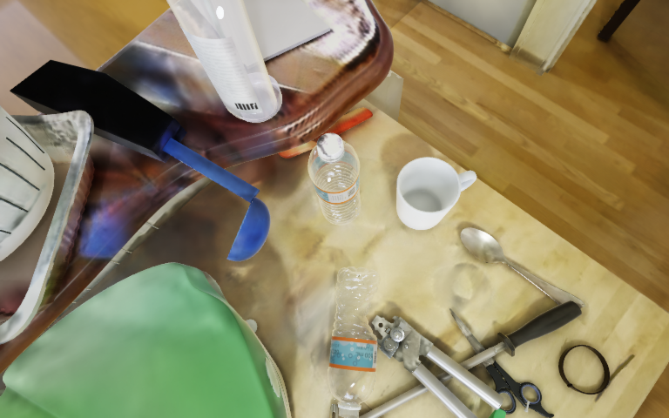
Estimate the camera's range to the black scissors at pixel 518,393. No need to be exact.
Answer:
Looks like 47 cm.
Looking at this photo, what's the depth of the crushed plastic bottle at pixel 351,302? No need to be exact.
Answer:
Around 50 cm.
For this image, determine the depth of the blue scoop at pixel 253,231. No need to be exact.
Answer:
Somewhere near 39 cm.
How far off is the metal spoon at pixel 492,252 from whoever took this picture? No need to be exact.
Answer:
I'd say 54 cm.
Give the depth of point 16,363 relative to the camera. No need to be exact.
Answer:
About 31 cm.
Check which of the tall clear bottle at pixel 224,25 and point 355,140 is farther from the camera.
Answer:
Point 355,140, it's more distant.
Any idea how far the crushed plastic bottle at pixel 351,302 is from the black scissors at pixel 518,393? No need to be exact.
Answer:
roughly 24 cm
